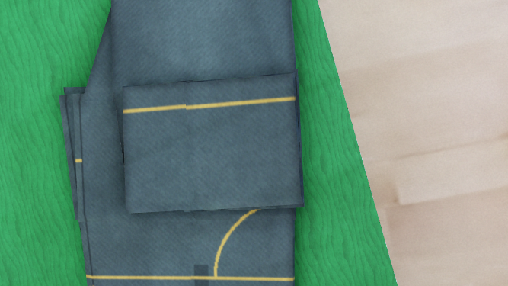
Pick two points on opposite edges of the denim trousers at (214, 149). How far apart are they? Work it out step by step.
True span ≈ 16.3 cm
Endpoints: (67, 162), (301, 142)
Span in pixels = √((301 − 67)² + (162 − 142)²) = 235 px
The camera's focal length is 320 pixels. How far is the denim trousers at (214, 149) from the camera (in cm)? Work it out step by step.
Depth = focal length × true span ÷ span in pixels = 320 × 16.3 ÷ 235 = 22.2 cm
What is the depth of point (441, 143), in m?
0.312
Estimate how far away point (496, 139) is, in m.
0.307
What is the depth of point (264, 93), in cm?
20.0
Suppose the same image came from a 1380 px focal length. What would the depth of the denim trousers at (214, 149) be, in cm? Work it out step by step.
Depth = focal length × true span ÷ span in pixels = 1380 × 16.3 ÷ 235 = 95.7 cm
